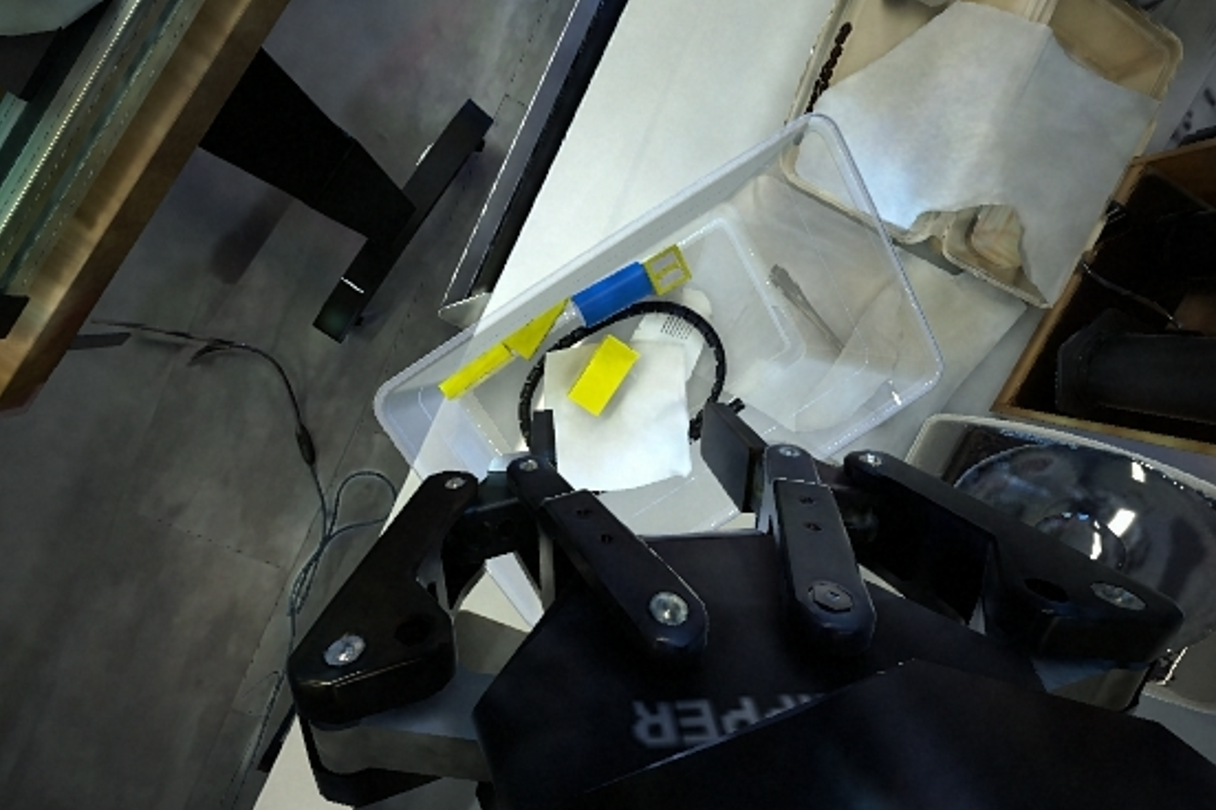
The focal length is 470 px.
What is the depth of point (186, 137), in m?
0.352
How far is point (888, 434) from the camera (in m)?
0.441
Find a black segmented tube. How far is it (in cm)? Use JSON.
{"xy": [701, 326], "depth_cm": 39.1}
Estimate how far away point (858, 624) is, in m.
0.068
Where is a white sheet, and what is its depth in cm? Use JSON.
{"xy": [1012, 91], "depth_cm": 35.7}
